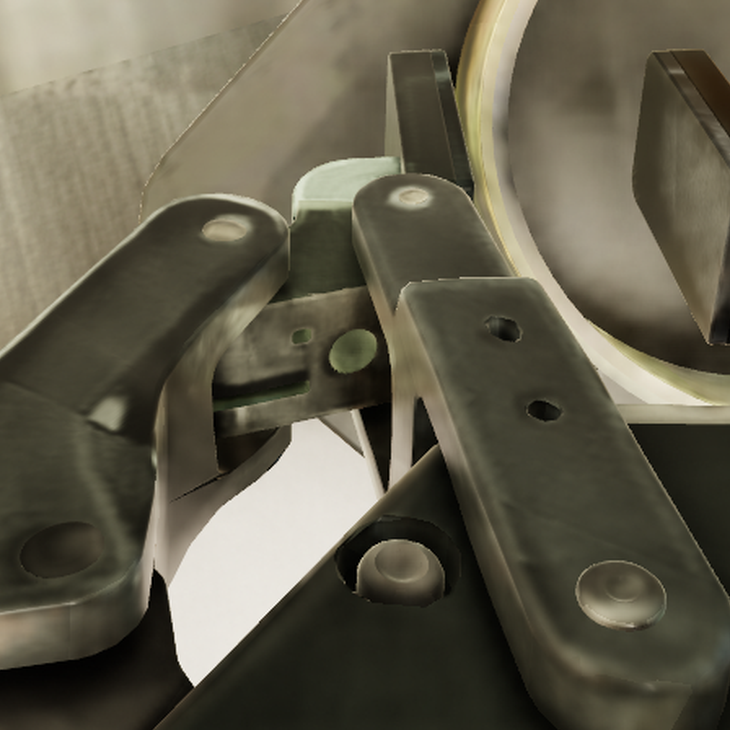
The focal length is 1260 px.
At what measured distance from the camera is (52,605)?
8.1 cm

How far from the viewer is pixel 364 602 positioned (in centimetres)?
8.6

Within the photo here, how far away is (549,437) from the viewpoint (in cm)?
9.0

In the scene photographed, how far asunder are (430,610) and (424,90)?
0.081 metres

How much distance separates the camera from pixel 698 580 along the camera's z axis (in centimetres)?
8.0

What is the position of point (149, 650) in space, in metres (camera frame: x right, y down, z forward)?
(-0.015, 0.019, 0.089)

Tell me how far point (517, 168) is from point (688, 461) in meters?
0.099

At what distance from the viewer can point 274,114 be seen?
18.7cm

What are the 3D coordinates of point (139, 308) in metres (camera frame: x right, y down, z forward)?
(-0.019, -0.005, 0.108)

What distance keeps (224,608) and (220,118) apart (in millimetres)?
276

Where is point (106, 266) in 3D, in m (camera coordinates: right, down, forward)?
(-0.024, -0.009, 0.113)

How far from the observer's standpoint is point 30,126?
0.906 meters

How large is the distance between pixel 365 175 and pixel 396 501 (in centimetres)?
5.5

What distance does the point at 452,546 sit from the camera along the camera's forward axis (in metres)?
0.091

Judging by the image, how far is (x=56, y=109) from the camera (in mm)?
905

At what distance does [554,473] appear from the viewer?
87 mm
